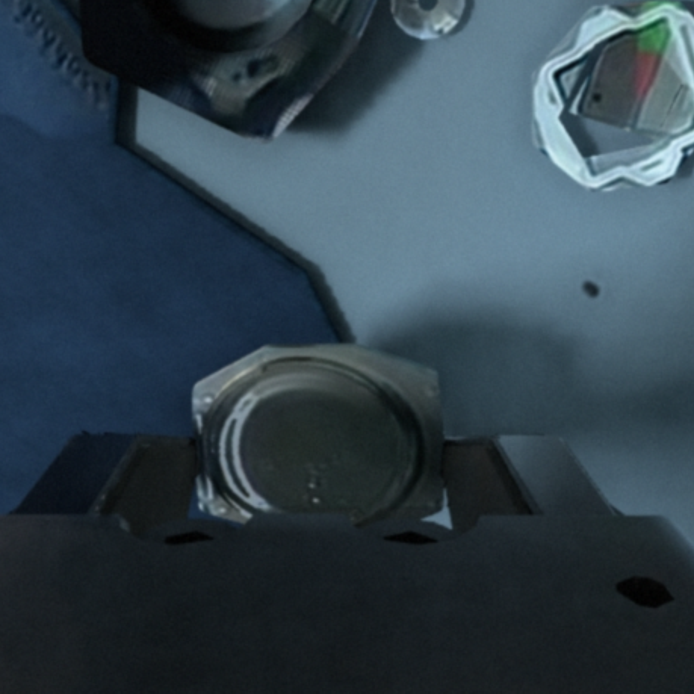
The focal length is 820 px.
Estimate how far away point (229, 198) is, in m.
0.13
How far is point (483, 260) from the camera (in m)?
0.14
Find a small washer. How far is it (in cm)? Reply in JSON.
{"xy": [449, 11], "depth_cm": 12.0}
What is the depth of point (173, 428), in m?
0.14
